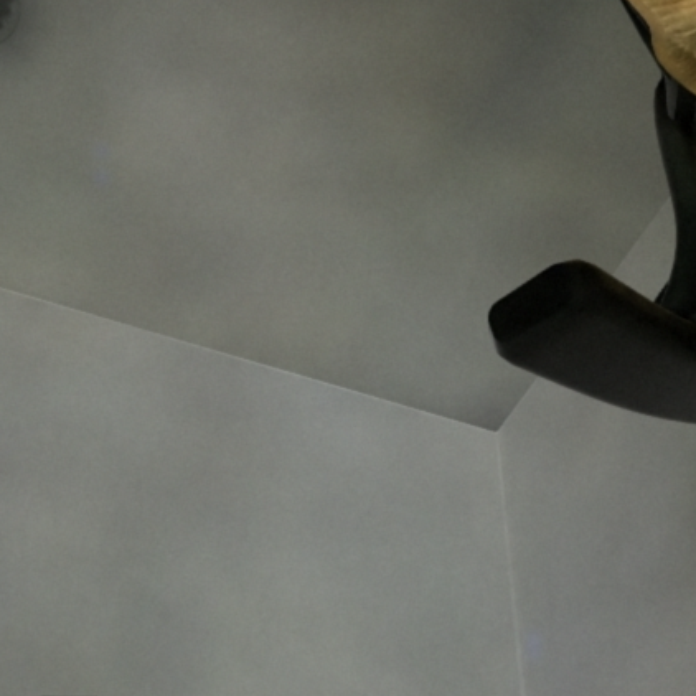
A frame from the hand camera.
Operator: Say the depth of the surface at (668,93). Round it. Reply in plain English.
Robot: The surface at (668,93) sits 76 centimeters from the camera.
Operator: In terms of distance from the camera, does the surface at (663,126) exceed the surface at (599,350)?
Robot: Yes.
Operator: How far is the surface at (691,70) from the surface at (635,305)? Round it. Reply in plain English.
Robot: Measured point to point, the surface at (691,70) and the surface at (635,305) are 25 centimeters apart.
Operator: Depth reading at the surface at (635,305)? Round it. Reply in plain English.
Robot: The scene depth at the surface at (635,305) is 48 centimeters.
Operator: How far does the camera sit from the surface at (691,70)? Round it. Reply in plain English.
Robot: The surface at (691,70) is at a depth of 68 centimeters.
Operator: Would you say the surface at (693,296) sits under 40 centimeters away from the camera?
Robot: No.
